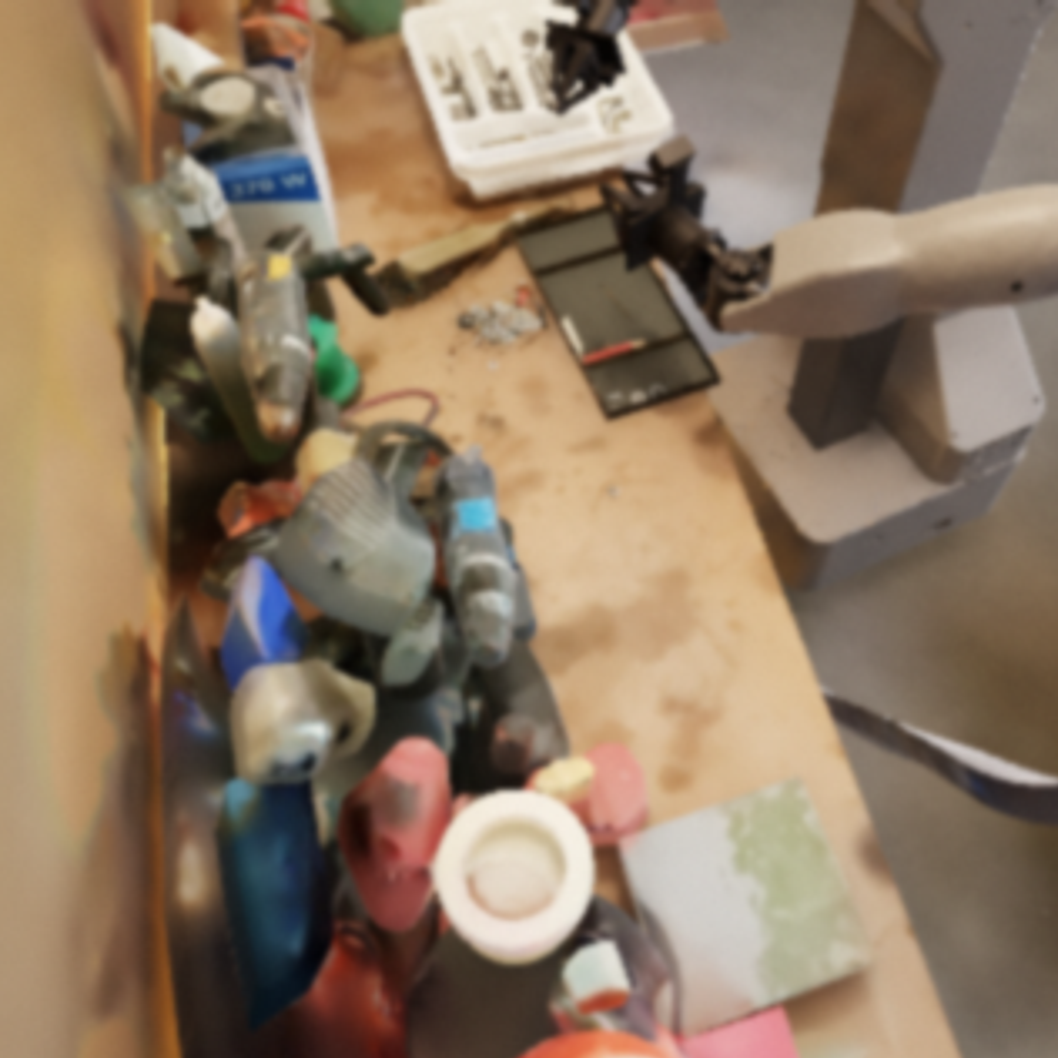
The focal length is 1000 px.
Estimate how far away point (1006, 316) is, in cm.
180.8
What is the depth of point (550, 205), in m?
1.38
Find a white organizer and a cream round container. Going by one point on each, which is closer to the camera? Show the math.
White organizer: at (453, 25), depth: about 156.7 cm
Cream round container: at (530, 878), depth: about 75.8 cm
Comparison: 75.8 < 156.7
Closer: cream round container
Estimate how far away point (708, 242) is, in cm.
102.9
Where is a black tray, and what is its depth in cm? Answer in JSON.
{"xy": [564, 256], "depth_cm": 135.2}
